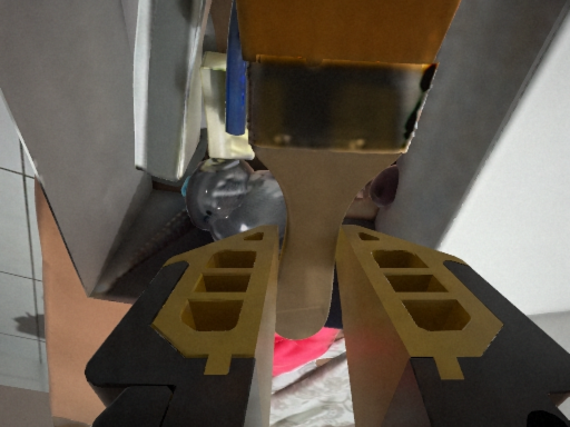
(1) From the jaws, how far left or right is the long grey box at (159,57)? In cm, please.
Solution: 7.0 centimetres to the left
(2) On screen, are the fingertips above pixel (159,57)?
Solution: no
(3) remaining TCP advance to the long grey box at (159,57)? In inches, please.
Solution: 4.2 inches
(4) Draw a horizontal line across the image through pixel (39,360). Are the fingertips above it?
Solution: yes
